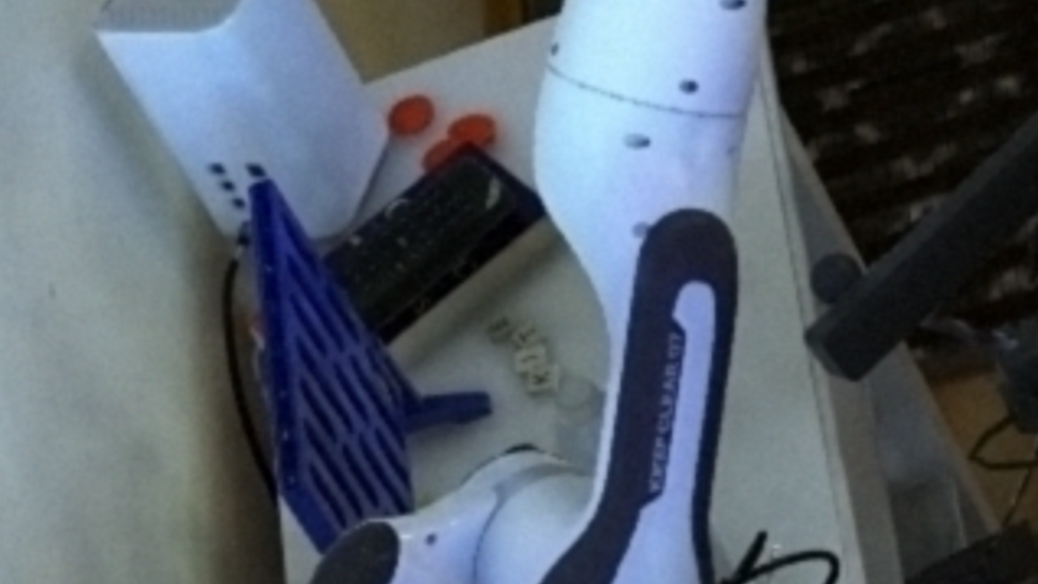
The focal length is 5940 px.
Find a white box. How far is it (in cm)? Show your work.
Position in the image: (174, 37)
Edge pixels: (167, 145), (336, 39)
Size in pixels = sqrt((336 - 167)^2 + (145 - 39)^2) = 199 px
Actual size ≈ 12.9 cm
Distance = focal length * actual size / size in pixels = 5940 * 12.9 / 199 = 385.1 cm
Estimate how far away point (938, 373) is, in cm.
449.2
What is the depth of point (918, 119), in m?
4.745
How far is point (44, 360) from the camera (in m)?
3.567
